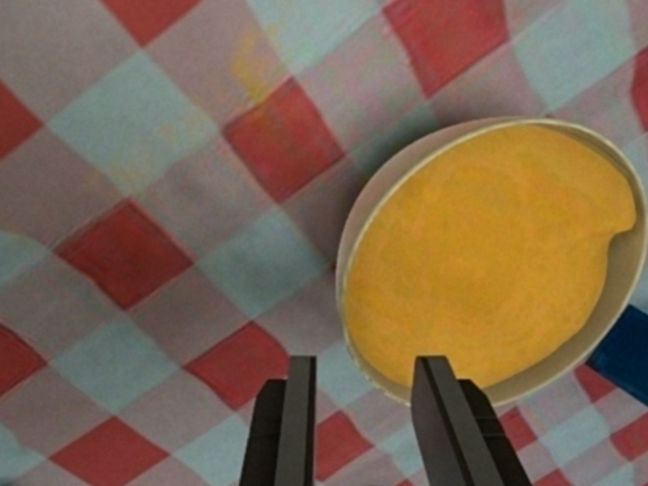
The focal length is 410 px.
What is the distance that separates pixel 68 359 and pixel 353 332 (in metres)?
0.14

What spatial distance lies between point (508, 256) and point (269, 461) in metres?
0.11

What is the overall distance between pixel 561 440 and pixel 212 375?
0.25 metres

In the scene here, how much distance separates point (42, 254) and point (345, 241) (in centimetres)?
12.9

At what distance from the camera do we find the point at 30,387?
0.653 feet

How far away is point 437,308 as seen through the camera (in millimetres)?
158

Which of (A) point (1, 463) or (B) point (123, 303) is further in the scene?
(A) point (1, 463)

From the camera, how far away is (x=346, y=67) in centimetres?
15.9

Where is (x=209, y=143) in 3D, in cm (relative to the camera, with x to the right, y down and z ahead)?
(-4.7, -4.2, 16.3)

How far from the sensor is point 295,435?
85mm

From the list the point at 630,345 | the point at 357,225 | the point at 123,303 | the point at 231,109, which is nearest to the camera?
the point at 357,225

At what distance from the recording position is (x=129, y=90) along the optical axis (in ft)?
0.48

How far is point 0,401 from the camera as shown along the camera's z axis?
0.20 meters

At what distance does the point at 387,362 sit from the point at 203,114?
12.2 cm

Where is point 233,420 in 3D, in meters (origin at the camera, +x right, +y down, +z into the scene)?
(-0.050, 0.094, 0.235)

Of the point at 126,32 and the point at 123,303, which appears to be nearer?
the point at 126,32

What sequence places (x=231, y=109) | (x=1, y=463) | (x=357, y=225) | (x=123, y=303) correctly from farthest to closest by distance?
(x=1, y=463)
(x=123, y=303)
(x=231, y=109)
(x=357, y=225)

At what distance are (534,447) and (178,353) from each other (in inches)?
9.92

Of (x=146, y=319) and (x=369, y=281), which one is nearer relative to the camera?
(x=369, y=281)

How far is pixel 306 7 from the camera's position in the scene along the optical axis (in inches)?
5.73

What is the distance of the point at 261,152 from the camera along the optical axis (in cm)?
16.9

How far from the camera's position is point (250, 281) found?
0.20 metres

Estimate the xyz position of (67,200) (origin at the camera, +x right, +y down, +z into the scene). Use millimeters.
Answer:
(-104, -18, 162)
